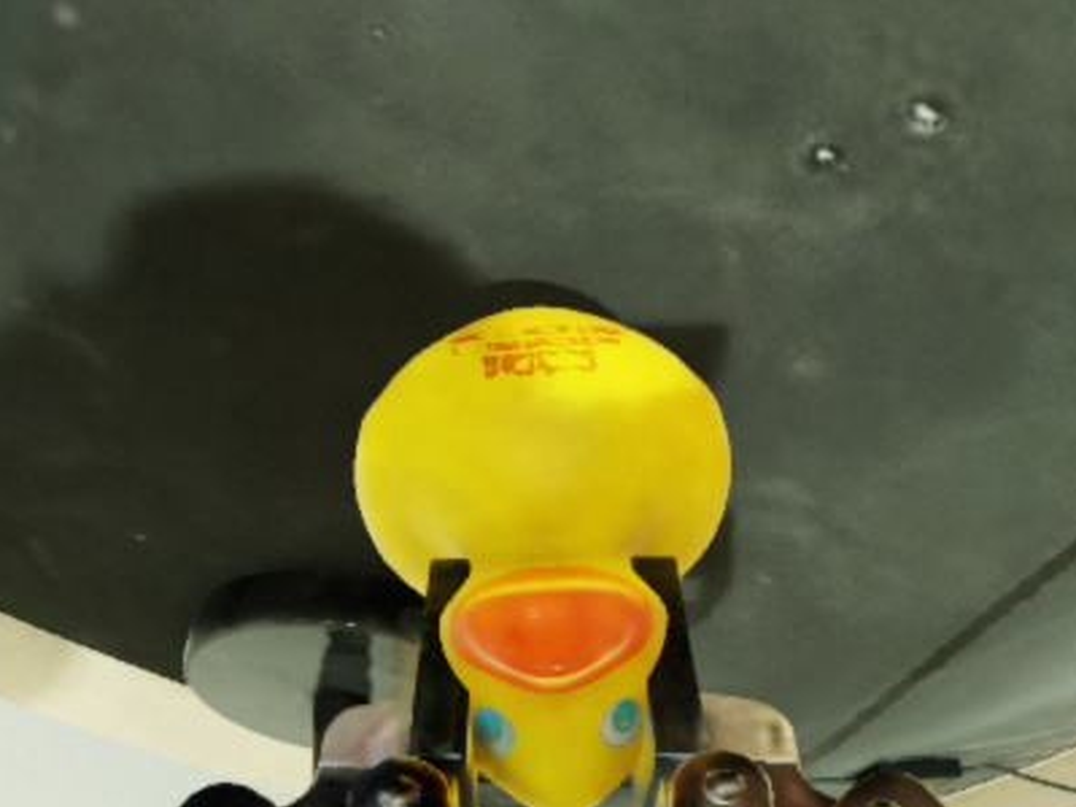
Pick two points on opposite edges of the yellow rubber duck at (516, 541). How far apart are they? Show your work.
True size ≈ 5.4 cm
Edges: (467, 687), (594, 315)
Size in pixels = √((594 − 467)² + (687 − 315)²) = 393 px
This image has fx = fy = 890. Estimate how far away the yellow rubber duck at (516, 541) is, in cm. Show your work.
Distance from the camera = focal length × true size / size in pixels = 890 × 5.4 / 393 = 12.2 cm
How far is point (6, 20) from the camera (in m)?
0.131
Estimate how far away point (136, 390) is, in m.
0.212
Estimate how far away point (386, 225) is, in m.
0.175
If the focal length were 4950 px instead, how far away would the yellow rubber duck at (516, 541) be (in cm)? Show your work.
Distance from the camera = focal length × true size / size in pixels = 4950 × 5.4 / 393 = 68.0 cm
